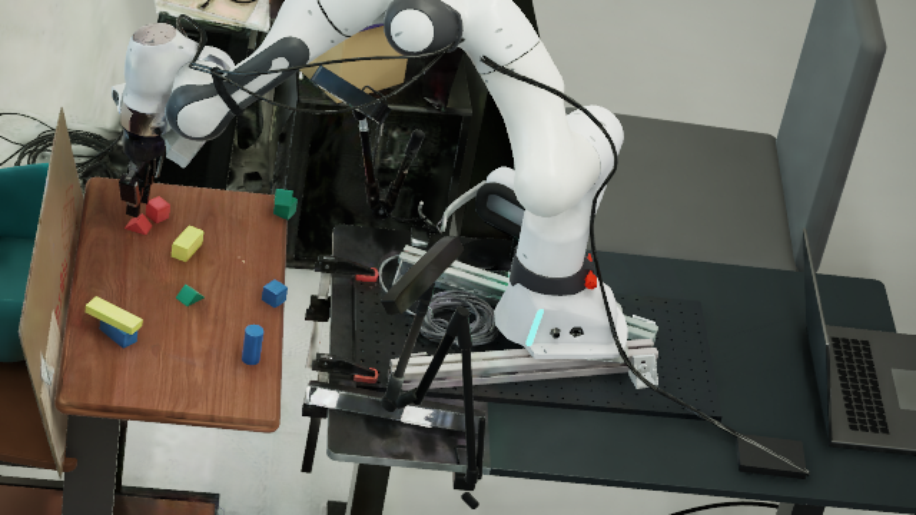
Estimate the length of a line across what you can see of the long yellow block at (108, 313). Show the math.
True size: about 9.3 cm
Opposite edges: (88, 303), (138, 328)
Size in pixels = sqrt((138 - 88)^2 + (328 - 303)^2) = 56 px
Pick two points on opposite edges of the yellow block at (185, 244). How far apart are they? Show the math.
True size: about 6.7 cm
Opposite edges: (175, 257), (200, 229)
Size in pixels = sqrt((200 - 175)^2 + (257 - 229)^2) = 38 px
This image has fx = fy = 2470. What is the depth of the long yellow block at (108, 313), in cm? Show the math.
Depth = focal length * true size / size in pixels = 2470 * 9.3 / 56 = 410.2 cm
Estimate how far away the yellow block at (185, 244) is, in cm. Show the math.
Depth = focal length * true size / size in pixels = 2470 * 6.7 / 38 = 435.5 cm
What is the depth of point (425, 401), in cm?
400.2
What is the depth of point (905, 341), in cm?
431.3
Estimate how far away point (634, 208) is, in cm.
491.2
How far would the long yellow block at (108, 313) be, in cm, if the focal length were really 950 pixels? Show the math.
Depth = focal length * true size / size in pixels = 950 * 9.3 / 56 = 157.8 cm
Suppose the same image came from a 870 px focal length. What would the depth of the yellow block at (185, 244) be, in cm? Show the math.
Depth = focal length * true size / size in pixels = 870 * 6.7 / 38 = 153.4 cm
